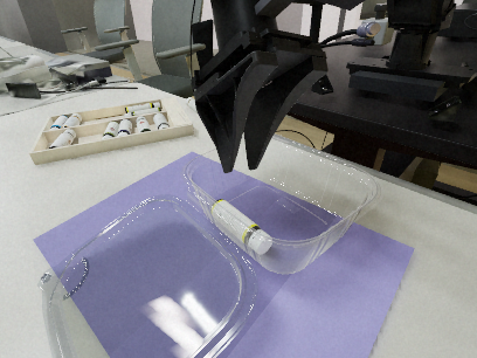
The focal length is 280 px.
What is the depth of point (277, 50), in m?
0.208
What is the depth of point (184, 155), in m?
0.479
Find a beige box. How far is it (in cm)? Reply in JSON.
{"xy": [172, 112], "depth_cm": 58.3}
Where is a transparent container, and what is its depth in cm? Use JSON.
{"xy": [128, 289], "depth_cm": 24.5}
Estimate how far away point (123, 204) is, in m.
0.372
